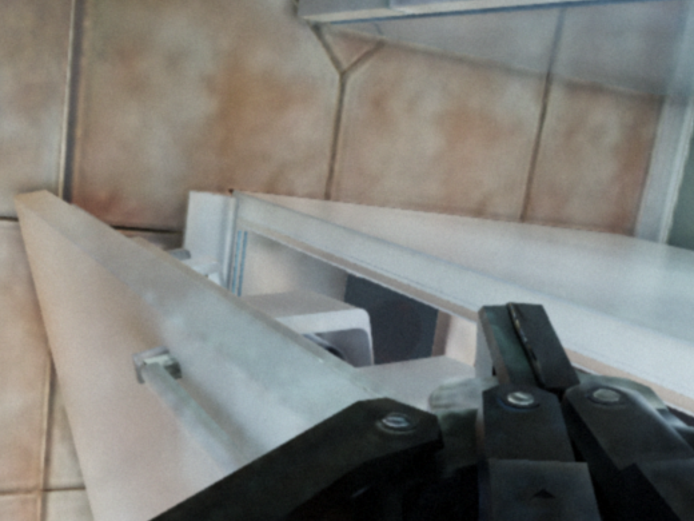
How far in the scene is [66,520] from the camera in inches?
45.33

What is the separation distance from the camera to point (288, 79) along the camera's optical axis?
118.1 cm

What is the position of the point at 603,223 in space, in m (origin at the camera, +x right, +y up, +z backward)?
(0.425, 0.058, -1.484)

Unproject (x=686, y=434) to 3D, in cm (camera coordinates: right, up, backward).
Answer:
(4.7, -2.4, -12.2)

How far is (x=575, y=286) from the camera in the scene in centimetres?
68.9

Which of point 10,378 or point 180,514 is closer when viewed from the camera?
point 180,514

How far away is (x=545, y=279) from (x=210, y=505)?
0.627 meters

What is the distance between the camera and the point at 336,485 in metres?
0.104

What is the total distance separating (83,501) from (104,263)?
2.003 feet

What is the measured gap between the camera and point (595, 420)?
0.381 ft

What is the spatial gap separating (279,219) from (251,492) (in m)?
0.917

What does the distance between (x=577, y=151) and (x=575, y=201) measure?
7.8 cm

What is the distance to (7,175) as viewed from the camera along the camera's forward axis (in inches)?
41.07

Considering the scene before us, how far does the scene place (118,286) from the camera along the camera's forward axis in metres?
0.633

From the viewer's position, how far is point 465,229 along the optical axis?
1081 millimetres

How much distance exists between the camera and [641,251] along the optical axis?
3.782 ft

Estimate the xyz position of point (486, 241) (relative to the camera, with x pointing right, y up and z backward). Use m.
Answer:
(0.150, 0.019, -0.963)

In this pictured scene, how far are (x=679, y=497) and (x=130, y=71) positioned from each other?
1065 mm

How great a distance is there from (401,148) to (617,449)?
1184 mm
